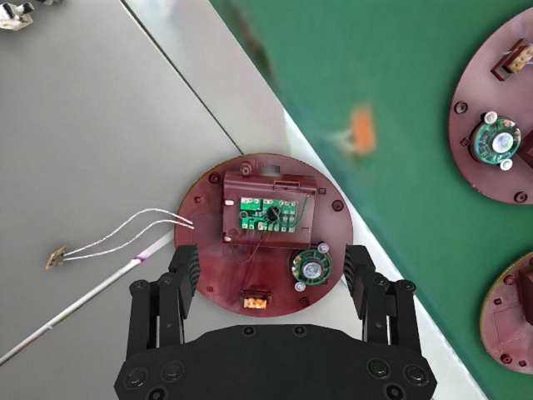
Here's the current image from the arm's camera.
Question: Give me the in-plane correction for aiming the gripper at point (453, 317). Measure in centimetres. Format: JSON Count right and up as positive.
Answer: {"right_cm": 14.7, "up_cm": -10.8}

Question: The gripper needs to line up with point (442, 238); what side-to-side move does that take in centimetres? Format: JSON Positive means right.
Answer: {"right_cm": 12.7}

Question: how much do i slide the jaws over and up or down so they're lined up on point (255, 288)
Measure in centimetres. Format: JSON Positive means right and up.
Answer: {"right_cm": -1.1, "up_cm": -7.3}

